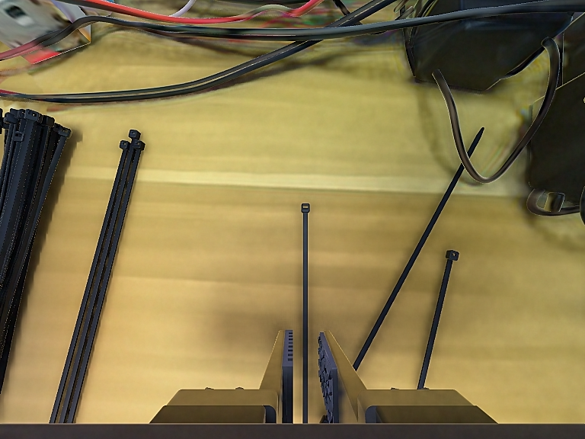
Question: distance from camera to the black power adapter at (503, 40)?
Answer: About 110 millimetres from the camera.

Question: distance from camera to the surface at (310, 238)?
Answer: About 136 millimetres from the camera.

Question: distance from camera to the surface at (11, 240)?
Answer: About 124 millimetres from the camera.

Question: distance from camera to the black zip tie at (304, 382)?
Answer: About 123 millimetres from the camera.

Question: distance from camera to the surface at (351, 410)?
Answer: About 62 millimetres from the camera.

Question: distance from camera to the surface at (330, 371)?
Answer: About 83 millimetres from the camera.

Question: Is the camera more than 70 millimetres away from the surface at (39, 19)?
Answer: Yes.

